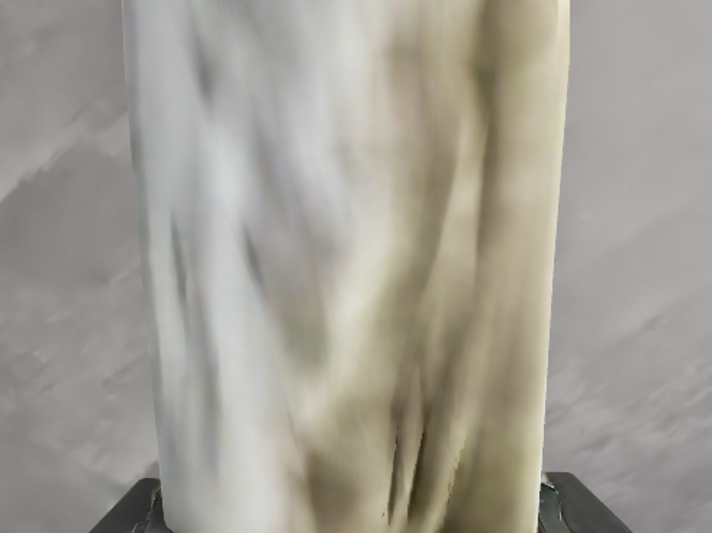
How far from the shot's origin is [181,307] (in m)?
0.079

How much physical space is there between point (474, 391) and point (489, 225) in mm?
13

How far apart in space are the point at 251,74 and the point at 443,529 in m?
0.039

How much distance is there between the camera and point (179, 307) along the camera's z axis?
3.10 inches

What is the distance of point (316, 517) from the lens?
0.283ft

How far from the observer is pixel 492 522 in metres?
0.083

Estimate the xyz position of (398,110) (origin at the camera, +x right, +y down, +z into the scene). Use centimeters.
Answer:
(0.3, -1.1, 7.5)

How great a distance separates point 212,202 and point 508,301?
22mm

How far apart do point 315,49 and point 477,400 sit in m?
0.029

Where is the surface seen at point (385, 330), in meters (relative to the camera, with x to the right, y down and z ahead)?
(0.002, 0.005, 0.081)

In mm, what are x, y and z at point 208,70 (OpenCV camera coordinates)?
(-10, -13, 74)

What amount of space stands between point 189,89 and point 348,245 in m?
0.015

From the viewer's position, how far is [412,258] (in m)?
0.078

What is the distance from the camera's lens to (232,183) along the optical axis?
2.98 inches

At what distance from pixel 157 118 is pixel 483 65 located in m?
0.023

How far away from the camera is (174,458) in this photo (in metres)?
0.083

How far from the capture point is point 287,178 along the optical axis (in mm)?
75

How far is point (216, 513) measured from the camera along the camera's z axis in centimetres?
8.4
